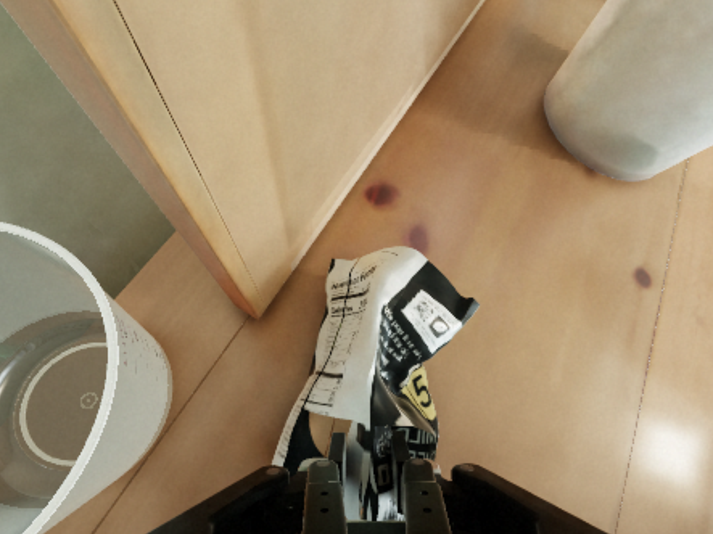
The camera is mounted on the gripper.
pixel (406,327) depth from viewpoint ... 18 centimetres.
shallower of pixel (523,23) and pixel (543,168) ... Pixel (543,168).
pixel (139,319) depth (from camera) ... 25 centimetres.
